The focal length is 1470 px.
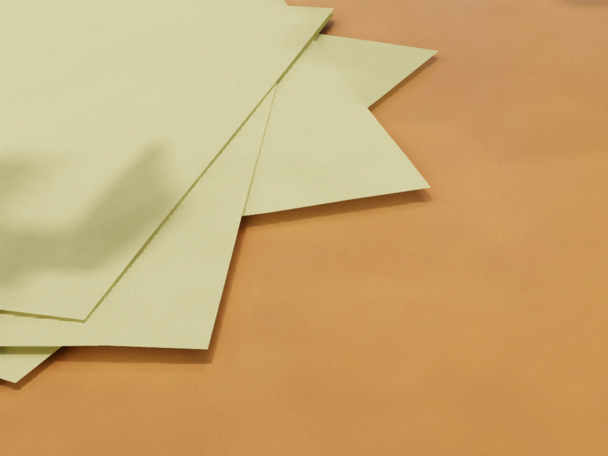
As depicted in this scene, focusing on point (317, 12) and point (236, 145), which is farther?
point (317, 12)

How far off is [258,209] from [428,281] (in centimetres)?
6.9

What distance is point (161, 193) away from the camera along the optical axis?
0.497 m

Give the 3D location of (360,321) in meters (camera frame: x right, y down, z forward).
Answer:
(0.017, 0.027, 0.430)

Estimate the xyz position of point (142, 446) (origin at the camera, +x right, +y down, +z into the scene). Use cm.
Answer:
(-4.2, 5.6, 37.8)

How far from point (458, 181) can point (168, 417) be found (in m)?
0.165

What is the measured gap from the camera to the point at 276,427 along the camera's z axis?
15.11 inches

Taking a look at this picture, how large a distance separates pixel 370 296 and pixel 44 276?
0.325 ft

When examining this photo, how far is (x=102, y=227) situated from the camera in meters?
0.475

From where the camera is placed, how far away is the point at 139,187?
501 mm

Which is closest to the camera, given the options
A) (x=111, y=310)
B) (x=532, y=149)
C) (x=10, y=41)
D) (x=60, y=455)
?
(x=60, y=455)

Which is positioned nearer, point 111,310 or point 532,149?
point 111,310

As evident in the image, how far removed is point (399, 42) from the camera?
25.09 inches

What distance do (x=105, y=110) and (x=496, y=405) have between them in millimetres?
234

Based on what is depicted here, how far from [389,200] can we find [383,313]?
0.248 ft

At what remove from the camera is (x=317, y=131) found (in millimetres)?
544

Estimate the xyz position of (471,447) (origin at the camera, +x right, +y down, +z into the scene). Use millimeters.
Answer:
(42, 56, 373)

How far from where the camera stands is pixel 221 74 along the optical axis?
0.594 meters

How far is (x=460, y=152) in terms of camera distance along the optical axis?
1.748 ft

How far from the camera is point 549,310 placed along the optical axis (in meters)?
0.432

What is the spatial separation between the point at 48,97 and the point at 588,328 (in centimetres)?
25.2

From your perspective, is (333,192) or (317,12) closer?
(333,192)

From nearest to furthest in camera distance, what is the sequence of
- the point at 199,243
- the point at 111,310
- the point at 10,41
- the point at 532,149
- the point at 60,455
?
the point at 60,455 < the point at 111,310 < the point at 199,243 < the point at 532,149 < the point at 10,41
